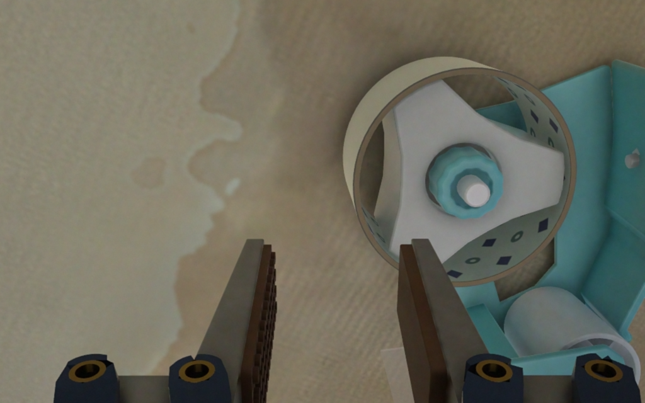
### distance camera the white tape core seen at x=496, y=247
0.270 m

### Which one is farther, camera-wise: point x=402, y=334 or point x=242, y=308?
point x=402, y=334

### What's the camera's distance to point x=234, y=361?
0.124 m

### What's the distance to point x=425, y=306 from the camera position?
0.143 m

